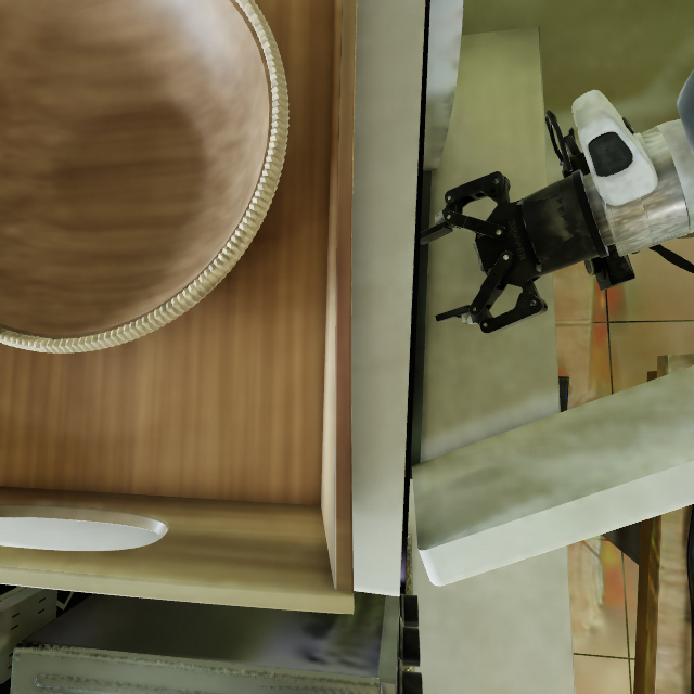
- i need the depth for pixel 191,0
Use millimeters. Just the number.
= 243
- Find the distance between pixel 532,573 and the camera. Use millimeters. Just the number.
= 507
- Give me the depth of pixel 689,305. Use millimeters. Just the number.
= 1357
- Taking 100mm as the threshold, is pixel 151,42 beyond it from the camera? (yes/no)
= yes
- How far away from the viewer does pixel 28,24 sit (millimeters)? Just the number.
= 263
- Report the depth value at pixel 286,670. Use millimeters. Just the number.
= 299
- In this picture, how far from the camera is pixel 339,203 (millimeters)? Just the number.
= 228
